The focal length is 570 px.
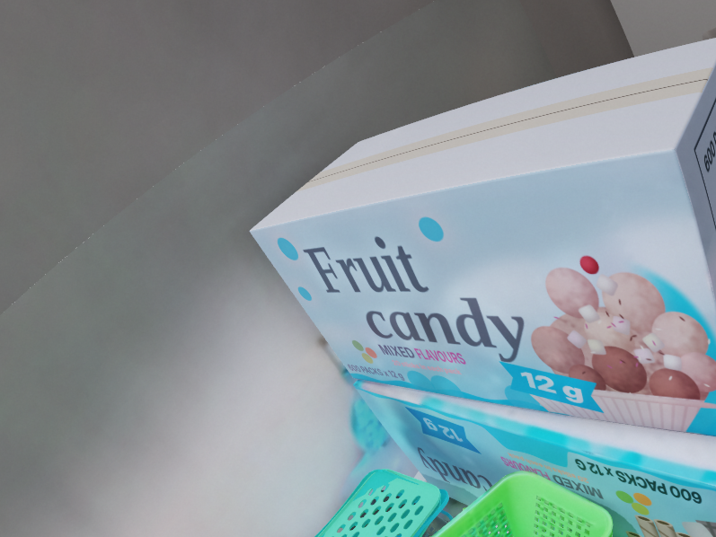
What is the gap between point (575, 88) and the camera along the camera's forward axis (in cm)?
45.8

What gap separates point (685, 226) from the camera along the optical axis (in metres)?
0.297

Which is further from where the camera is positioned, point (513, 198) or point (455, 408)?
point (455, 408)

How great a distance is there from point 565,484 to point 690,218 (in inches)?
13.07

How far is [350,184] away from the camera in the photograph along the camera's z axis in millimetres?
586

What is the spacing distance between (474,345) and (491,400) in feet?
0.267

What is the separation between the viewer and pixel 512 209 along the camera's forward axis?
384 mm

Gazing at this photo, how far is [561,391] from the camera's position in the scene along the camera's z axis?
0.475 metres

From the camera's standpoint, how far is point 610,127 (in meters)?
0.345

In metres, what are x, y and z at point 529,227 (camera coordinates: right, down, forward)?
(0.118, -0.029, 0.384)

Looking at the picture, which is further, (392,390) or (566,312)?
(392,390)

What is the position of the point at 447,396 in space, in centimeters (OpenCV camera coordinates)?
(10.1, 14.4, 63.0)

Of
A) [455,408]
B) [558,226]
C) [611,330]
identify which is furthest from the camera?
[455,408]

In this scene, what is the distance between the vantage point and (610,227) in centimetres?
33.7

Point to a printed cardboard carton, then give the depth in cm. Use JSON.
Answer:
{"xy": [496, 281], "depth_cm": 44.3}

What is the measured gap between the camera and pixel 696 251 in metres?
0.302

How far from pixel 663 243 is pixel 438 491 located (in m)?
0.486

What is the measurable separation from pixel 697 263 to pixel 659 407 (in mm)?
151
